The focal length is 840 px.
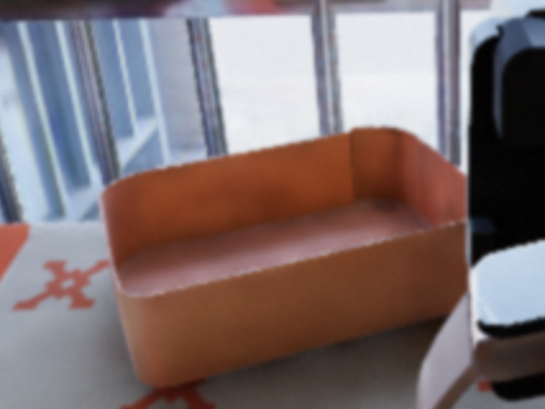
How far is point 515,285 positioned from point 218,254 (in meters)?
0.37

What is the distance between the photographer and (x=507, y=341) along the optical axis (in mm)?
94

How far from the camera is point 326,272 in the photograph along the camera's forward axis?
14.46 inches

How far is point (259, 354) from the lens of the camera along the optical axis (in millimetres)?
375

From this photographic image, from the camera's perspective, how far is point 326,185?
49.6 centimetres

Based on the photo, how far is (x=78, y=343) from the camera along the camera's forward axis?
1.342ft

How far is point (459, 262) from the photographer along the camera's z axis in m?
0.38

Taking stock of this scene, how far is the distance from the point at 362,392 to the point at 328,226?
149 mm

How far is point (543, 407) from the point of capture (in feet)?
1.08

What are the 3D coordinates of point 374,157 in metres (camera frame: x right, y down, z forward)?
(0.062, -0.028, 0.499)

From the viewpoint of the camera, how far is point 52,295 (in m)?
0.45

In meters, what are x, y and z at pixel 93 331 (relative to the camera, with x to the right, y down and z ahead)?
(-0.084, 0.061, 0.417)

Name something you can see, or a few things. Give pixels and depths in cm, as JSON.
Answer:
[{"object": "orange-pink tray", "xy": [234, 256], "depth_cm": 46.4}, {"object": "pink smartwatch", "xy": [536, 313], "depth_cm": 9.4}]
